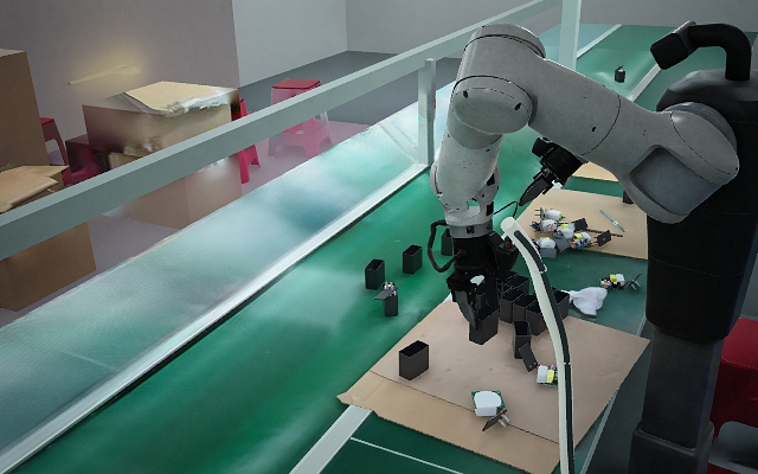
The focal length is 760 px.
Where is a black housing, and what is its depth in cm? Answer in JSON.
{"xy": [488, 312], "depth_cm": 135.4}
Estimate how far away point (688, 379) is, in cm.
129.4
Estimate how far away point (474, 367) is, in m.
1.378
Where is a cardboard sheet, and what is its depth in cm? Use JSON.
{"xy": [455, 428], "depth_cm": 122.5}
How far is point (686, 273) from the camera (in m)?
1.196
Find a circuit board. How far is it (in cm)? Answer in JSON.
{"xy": [490, 401], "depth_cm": 125.6}
